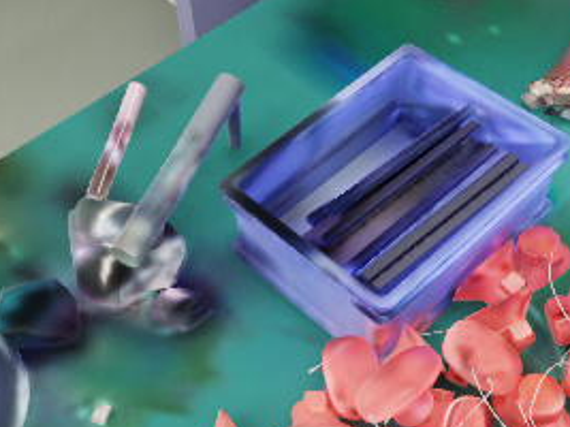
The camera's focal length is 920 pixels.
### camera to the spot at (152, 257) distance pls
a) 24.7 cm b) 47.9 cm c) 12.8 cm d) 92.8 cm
d

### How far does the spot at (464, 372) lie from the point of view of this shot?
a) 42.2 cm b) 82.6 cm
b

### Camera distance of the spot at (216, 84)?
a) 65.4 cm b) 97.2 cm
b

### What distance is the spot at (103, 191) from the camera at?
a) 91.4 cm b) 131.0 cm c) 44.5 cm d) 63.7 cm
a

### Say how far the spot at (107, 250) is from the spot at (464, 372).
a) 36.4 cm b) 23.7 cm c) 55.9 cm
a

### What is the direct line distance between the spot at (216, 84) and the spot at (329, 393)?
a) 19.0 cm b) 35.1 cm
b

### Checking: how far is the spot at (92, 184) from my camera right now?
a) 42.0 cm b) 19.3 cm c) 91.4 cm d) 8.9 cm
c

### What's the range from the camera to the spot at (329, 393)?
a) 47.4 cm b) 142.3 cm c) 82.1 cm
c

